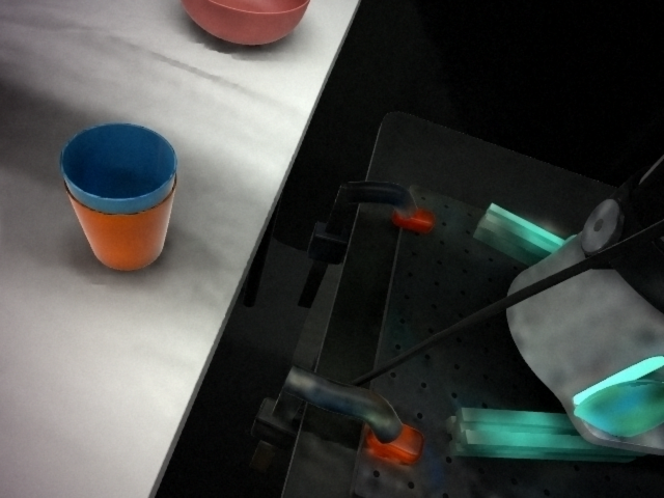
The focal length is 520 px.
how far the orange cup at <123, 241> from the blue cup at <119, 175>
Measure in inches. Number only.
2.6
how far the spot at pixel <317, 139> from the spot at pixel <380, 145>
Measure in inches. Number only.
31.6
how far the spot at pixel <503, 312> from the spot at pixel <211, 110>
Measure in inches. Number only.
14.6
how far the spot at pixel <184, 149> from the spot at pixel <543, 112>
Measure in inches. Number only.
35.7
